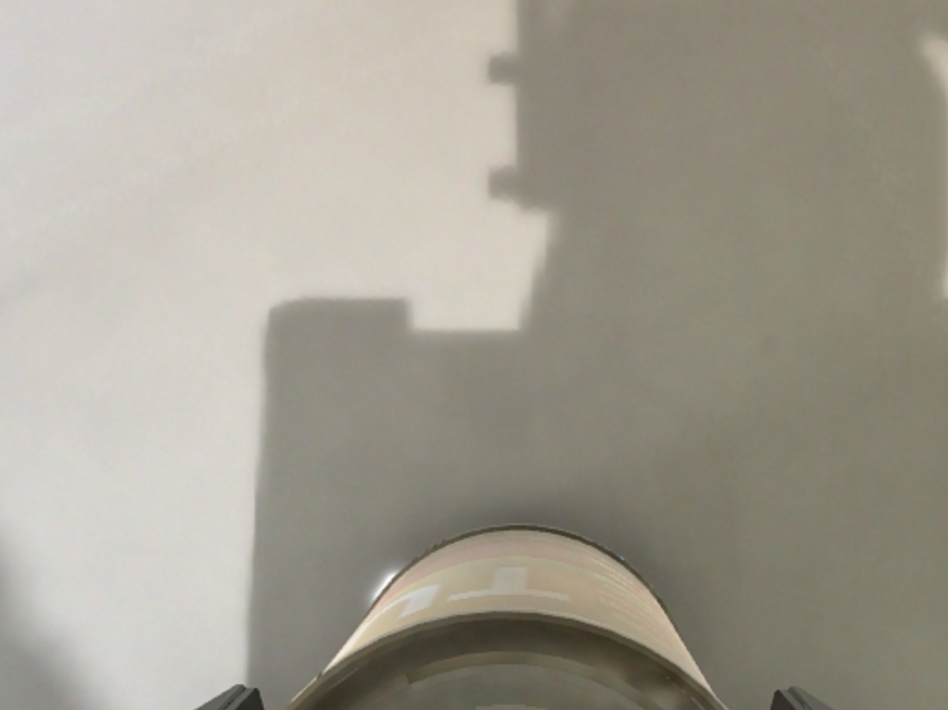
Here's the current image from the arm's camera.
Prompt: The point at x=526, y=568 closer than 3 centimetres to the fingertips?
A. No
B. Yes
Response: B.

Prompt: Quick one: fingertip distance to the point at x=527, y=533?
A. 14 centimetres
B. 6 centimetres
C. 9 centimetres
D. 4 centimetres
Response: D.

